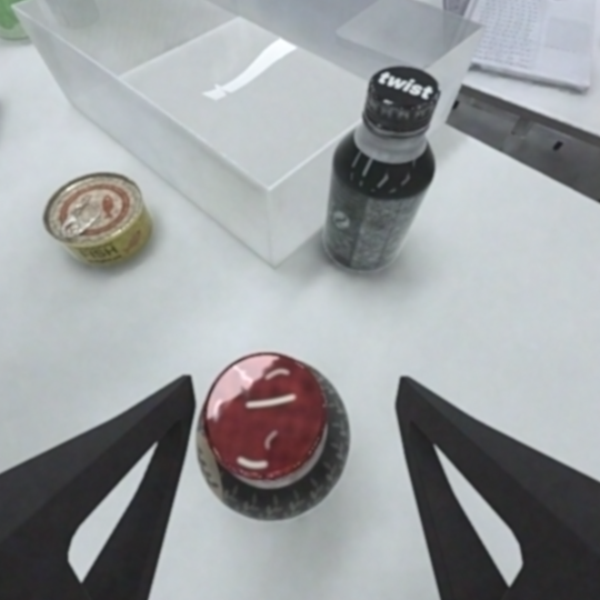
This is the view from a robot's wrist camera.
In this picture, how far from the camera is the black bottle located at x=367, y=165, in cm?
19.7

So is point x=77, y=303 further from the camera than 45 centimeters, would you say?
No.

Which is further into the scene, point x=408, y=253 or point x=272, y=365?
point x=408, y=253

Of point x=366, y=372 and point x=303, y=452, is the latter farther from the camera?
No.

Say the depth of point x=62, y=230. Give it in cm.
25.6

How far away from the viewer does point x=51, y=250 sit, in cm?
28.5

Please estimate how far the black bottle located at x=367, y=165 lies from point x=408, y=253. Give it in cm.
11.4

